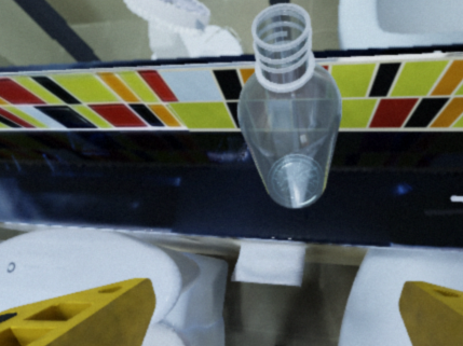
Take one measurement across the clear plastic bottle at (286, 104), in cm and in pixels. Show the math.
Real size ≈ 6.1 cm
Edges: (239, 96), (342, 114)
Apparent size = √((342 - 239)² + (114 - 96)²) = 105 px
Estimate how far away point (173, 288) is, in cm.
42.2
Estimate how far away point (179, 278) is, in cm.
43.5
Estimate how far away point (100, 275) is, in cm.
44.3
